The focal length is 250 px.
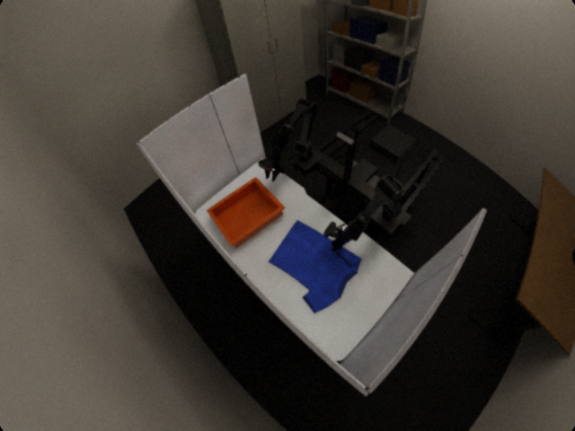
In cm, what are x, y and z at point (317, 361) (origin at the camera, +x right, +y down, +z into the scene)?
(22.0, 106.8, 157.3)

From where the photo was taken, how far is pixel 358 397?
139.4 centimetres

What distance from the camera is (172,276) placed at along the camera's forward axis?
2016 mm

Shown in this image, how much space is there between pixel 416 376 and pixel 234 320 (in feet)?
4.926

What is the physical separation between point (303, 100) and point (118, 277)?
1476mm

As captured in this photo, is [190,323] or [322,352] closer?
[322,352]

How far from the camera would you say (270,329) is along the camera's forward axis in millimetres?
1731

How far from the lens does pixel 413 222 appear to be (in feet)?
6.750

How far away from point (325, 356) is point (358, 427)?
5.022 ft

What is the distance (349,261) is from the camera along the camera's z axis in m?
1.200

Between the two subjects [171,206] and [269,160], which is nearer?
[269,160]

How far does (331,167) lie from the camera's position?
1424mm

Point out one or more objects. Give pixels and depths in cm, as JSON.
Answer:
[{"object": "tub", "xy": [234, 223], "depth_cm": 138.5}]

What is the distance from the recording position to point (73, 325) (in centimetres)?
56.7

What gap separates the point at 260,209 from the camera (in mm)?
1414

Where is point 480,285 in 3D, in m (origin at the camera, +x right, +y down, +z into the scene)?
(1.725, 0.623, 1.667)

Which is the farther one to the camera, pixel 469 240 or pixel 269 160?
pixel 269 160

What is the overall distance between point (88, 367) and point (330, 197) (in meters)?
1.916
